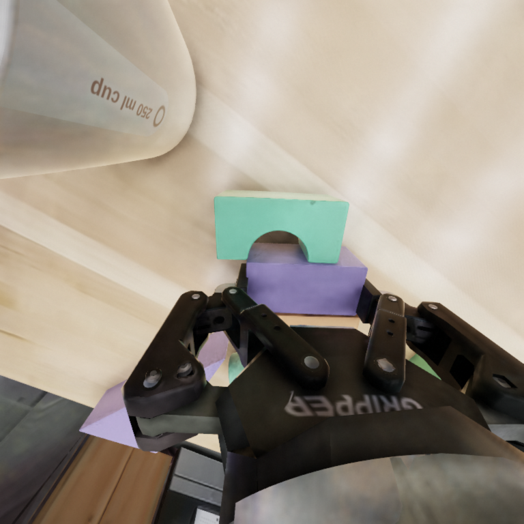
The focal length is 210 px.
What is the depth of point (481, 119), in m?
0.134
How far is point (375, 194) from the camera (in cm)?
15.2
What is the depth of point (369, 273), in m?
0.178
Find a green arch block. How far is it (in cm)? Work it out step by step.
Pixel: (313, 230)
Edges: (215, 224), (344, 229)
Span in the image = sqrt((344 - 215)**2 + (229 - 224)**2) = 129 px
Actual span ~ 7.4 cm
Distance from the camera = focal length * actual span / span in the image = 210 * 7.4 / 129 = 12.0 cm
